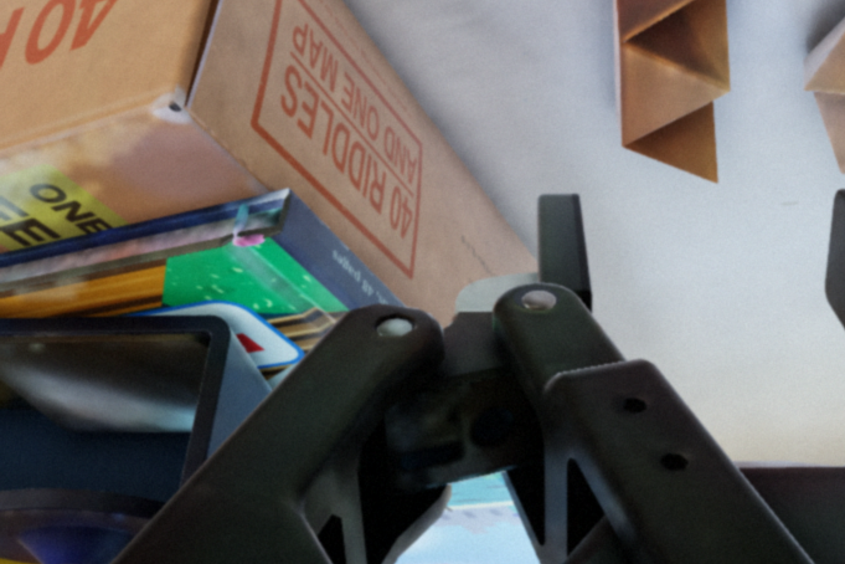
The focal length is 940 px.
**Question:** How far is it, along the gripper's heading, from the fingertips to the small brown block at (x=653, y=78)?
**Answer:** approximately 20 mm

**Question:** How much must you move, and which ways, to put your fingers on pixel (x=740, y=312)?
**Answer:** 39 mm right / 78 mm down / 111 mm forward

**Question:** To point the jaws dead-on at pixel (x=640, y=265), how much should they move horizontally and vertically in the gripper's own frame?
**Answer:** 4 mm right / 54 mm down

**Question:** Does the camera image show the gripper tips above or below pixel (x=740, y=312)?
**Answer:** above

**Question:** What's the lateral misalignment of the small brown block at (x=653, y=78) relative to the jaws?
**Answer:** 7 mm left

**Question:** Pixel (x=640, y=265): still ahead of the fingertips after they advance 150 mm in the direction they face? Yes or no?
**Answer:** no

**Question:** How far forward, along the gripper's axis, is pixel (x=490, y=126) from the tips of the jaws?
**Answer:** approximately 60 mm

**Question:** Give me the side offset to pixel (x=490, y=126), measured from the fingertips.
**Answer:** 39 mm left

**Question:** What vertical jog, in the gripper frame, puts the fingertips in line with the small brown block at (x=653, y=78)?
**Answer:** 24 mm up

